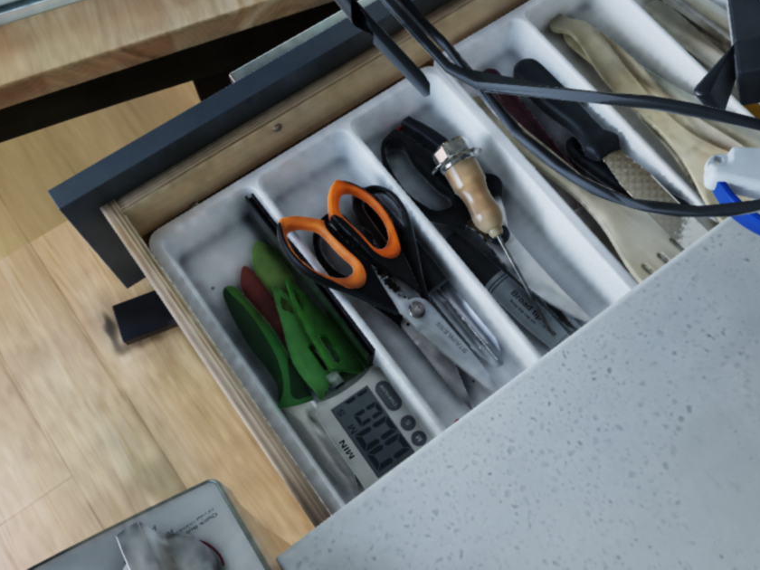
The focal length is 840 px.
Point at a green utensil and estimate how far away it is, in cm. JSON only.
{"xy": [241, 311], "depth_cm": 67.6}
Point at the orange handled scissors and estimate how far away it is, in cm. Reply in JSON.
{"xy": [362, 283], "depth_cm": 64.8}
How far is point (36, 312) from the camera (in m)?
1.488
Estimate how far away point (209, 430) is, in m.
1.411
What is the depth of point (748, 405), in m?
0.513
